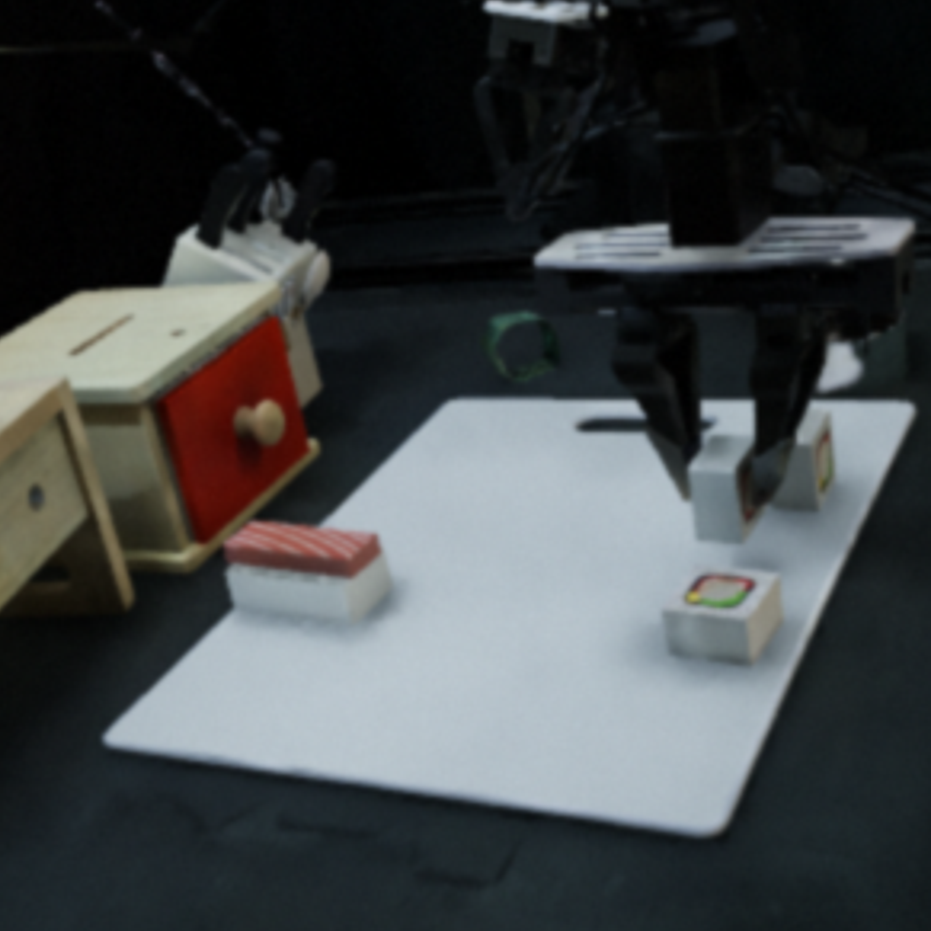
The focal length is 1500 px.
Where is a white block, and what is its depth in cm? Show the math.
Position in the image: (727, 500)
Opposite edges: (721, 435), (733, 543)
Size in pixels = √((733 - 721)² + (543 - 435)²) = 109 px
Physical size ≈ 4.8 cm
Distance = focal length × physical size / size in pixels = 1500 × 4.8 / 109 = 66.1 cm
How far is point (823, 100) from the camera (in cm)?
122.5
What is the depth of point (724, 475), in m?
0.63
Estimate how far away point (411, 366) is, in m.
1.00
